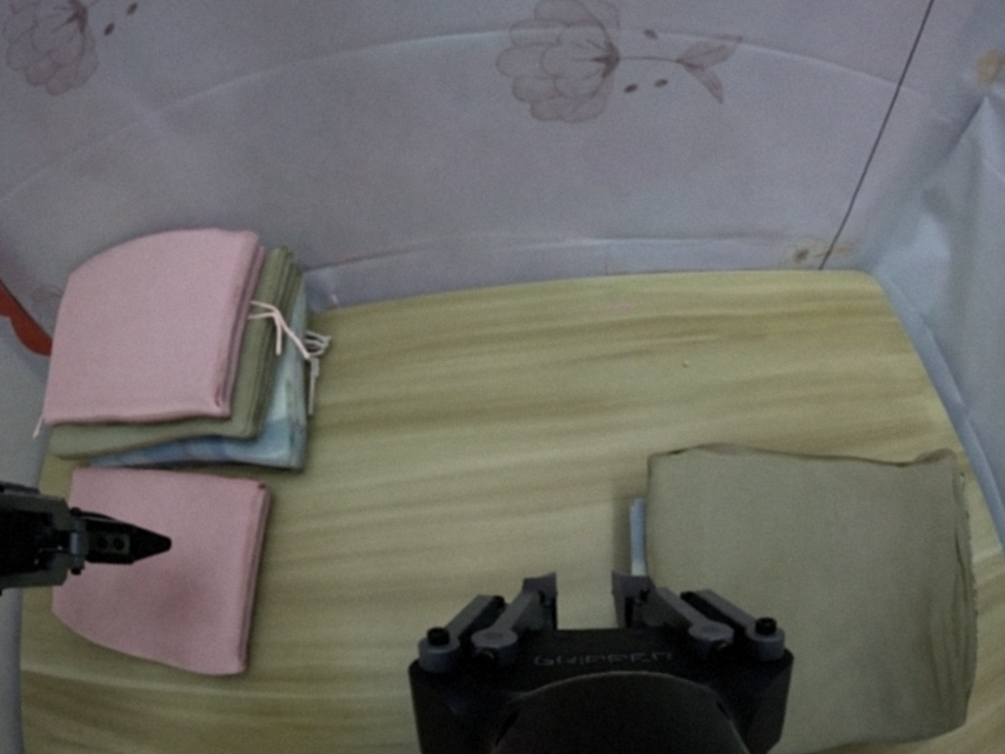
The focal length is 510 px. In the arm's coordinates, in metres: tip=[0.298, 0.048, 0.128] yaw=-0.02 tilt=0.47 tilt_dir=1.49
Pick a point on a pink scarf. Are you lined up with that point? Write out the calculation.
Pink scarf: pixel (120, 342)
Spot straight below the gripper: (569, 609)
Error right in the image ≈ -0.369 m
Error up in the image ≈ 0.163 m
Image right, in the arm's axes = (cos(yaw), sin(yaw)) = (cos(-0.02), sin(-0.02)) = (1.000, -0.020)
Image up, in the arm's axes = (-sin(yaw), cos(yaw)) = (0.020, 1.000)
Move = error right × image right + error up × image up = -0.369 × (1.000, -0.020) + 0.163 × (0.020, 1.000) = (-0.366, 0.170) m
Goal = tip + move = (0.298, 0.048) + (-0.366, 0.170) = (-0.068, 0.218) m
Distance to move = √((-0.366)² + 0.170²) = 0.404 m
Lined up (within 0.02 m)? 0.404 ≥ 0.02, so no
